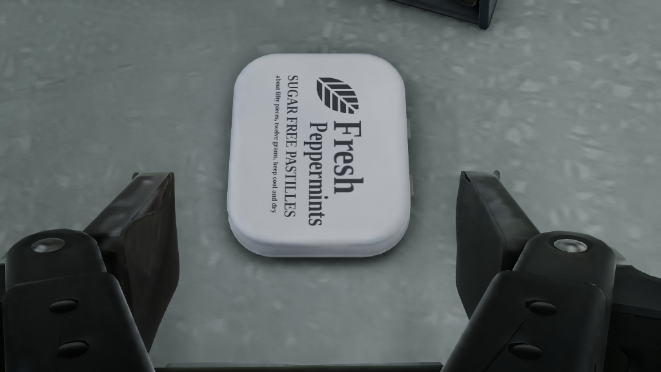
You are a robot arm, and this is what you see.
> How big is the sideways gap from the hand to the small white case located at (351, 127), and which way, in millimetres?
Right 9 mm
> How big is the sideways gap from the hand to the point at (611, 217), and which way, in millimetres?
Right 82 mm
> How big is the sideways gap from the hand to the point at (299, 332), and which way, in millimetres?
Left 5 mm
> How big is the sideways gap from the hand to the point at (502, 159), and which way, in millimetres?
Right 53 mm
> in gripper-cam coordinates, is the point at (299, 332) an up move or a down move?
Down
> Distance the end effector must still advance to draw level with the point at (299, 332), in millimetres?
36 mm
> How far is it, along the gripper's heading, from the fingertips to the small white case located at (351, 127), in millimetres?
60 mm
